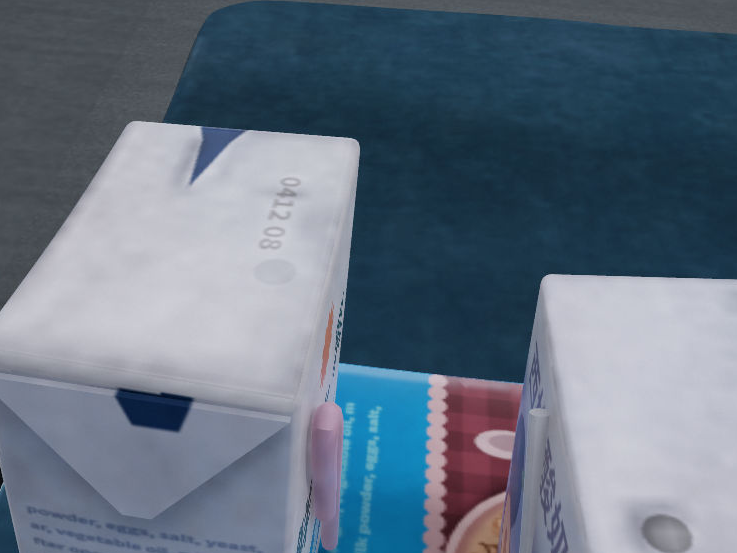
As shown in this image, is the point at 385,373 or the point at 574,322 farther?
the point at 385,373

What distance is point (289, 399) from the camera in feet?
0.374

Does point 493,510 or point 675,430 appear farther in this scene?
point 493,510

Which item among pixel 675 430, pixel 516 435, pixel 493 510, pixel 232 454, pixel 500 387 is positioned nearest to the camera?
pixel 232 454

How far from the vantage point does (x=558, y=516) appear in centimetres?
14.3

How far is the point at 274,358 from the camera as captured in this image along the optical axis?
0.389 feet

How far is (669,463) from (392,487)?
11.3 centimetres

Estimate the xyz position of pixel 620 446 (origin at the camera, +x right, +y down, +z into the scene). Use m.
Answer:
(0.037, 0.025, 0.142)

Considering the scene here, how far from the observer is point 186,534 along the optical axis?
131 millimetres

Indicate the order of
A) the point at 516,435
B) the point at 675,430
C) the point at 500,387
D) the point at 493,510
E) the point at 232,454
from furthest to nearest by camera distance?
the point at 500,387 → the point at 493,510 → the point at 516,435 → the point at 675,430 → the point at 232,454

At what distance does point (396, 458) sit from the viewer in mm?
250

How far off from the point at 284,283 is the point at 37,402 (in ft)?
0.118

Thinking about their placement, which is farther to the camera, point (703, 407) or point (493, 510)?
point (493, 510)

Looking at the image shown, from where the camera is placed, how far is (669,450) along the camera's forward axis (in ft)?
0.463

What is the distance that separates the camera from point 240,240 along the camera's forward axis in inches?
5.46

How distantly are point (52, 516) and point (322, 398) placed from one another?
43mm

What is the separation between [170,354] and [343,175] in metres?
0.049

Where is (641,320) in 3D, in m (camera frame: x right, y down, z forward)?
(0.046, 0.007, 0.163)

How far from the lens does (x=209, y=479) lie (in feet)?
0.405

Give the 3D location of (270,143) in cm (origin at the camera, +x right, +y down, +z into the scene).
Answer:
(-1.7, -2.3, 16.1)

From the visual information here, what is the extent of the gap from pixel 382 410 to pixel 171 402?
0.500 ft

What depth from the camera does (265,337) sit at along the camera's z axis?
12.2 centimetres

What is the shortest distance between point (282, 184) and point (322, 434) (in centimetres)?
4.3
